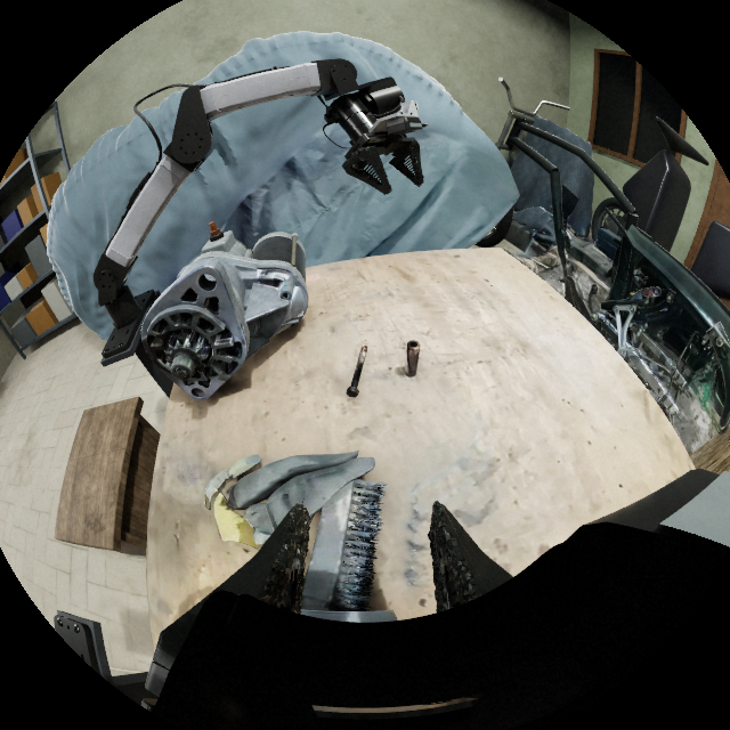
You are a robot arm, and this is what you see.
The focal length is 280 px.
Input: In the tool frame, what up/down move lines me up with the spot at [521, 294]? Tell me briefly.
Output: Shift 0.9 inches up.
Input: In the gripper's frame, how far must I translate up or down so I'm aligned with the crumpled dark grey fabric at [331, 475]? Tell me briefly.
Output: It's 2.4 inches down.
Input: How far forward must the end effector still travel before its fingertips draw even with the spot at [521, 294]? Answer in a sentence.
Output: Only counting the approach direction, the spot at [521, 294] is forward of the fingertip plane by 14.0 inches.
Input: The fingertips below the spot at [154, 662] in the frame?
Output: No.
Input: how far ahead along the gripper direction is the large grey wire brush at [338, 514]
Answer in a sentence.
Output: The approach-axis offset between the TCP and the large grey wire brush is 1.9 inches.
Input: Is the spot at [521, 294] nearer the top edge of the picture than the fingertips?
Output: Yes.
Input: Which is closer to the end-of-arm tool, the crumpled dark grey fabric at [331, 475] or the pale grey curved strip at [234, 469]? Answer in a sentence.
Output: Measured against the crumpled dark grey fabric and the pale grey curved strip at [234, 469], the gripper tips sit closer to the crumpled dark grey fabric.
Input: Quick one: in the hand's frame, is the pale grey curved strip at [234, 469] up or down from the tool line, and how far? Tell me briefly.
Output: Go 3.4 inches down.
